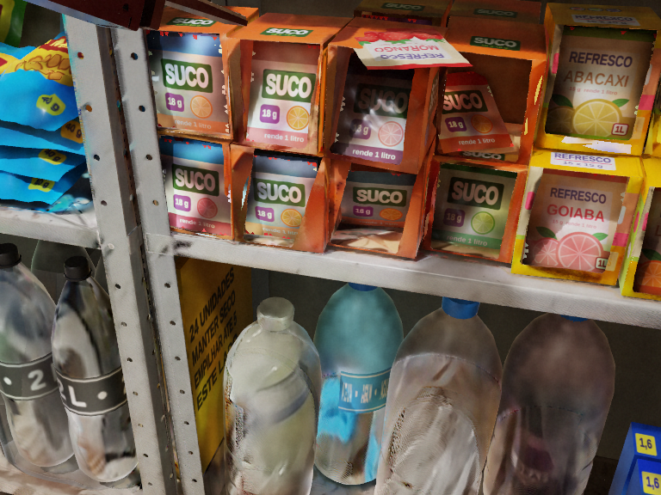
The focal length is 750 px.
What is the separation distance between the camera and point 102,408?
934 mm

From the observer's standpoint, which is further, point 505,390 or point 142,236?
point 505,390

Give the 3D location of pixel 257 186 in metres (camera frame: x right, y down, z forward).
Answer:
(-0.071, -0.059, 0.732)

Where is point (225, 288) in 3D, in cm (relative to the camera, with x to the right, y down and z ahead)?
(-13.9, 5.4, 99.8)

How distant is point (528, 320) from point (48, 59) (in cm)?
72.2

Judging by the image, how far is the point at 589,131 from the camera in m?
0.696

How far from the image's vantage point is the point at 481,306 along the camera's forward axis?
3.594 feet

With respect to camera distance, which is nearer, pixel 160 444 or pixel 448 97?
pixel 448 97

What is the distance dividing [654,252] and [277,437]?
49.7 cm

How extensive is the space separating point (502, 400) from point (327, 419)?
0.240 metres

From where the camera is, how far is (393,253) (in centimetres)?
74.1

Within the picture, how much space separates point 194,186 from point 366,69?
0.204 meters

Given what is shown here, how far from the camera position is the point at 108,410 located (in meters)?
0.940

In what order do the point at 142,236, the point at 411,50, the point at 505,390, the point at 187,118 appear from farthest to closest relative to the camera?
the point at 505,390 > the point at 142,236 > the point at 187,118 > the point at 411,50

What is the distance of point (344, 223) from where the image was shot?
0.789 m

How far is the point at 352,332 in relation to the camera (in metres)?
0.959

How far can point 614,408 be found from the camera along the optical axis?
1127 mm

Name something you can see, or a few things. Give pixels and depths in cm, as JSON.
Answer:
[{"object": "large plastic bottle", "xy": [275, 445], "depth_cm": 94.1}]
